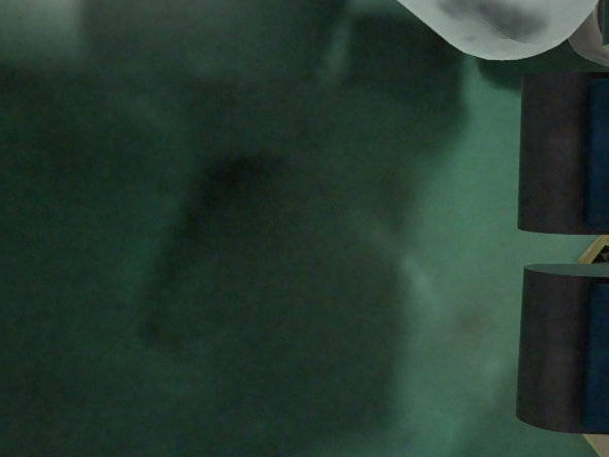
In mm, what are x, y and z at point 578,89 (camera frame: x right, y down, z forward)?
(40, -21, 118)

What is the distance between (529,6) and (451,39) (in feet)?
0.045

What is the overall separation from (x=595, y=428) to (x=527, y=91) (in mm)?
52

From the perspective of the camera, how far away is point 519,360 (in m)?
0.130

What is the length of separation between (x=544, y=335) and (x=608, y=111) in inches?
1.38

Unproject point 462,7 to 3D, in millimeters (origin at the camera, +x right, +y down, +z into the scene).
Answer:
(23, -32, 115)

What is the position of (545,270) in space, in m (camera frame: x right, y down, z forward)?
(0.038, 0.007, 0.127)

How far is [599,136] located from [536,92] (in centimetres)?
1.2

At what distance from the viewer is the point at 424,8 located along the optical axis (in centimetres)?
11.9

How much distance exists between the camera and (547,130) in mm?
121

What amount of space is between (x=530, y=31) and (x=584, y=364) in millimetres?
50

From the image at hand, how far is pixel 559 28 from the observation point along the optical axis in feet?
0.396

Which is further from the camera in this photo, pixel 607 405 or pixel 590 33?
pixel 590 33

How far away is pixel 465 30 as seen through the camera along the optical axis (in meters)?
0.119

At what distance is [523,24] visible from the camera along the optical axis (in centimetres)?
11.7

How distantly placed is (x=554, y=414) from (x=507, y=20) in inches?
2.36

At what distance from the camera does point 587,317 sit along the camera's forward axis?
0.121m

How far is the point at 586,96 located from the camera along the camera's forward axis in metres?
0.118

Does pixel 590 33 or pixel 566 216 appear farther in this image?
pixel 590 33

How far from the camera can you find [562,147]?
4.71 inches
